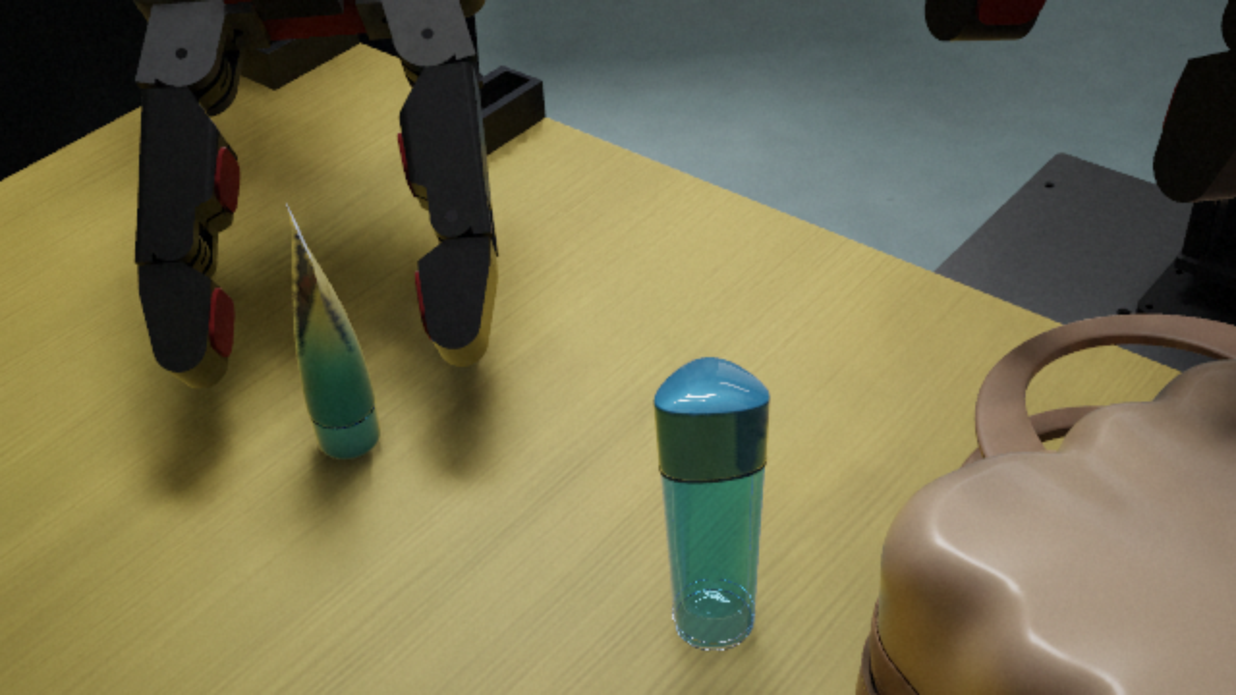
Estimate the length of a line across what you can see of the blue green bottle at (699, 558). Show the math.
True span ≈ 3.6 cm
Endpoints: (668, 560), (758, 555)
Span in pixels = sqrt((758 - 668)^2 + (560 - 555)^2) = 90 px
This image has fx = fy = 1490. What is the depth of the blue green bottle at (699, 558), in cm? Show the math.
Distance = focal length * true span / span in pixels = 1490 * 3.6 / 90 = 59.6 cm
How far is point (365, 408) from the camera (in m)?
0.714
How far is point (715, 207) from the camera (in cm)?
87.5
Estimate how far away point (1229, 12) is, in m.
0.480
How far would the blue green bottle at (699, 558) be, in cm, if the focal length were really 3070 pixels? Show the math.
Distance = focal length * true span / span in pixels = 3070 * 3.6 / 90 = 122.8 cm
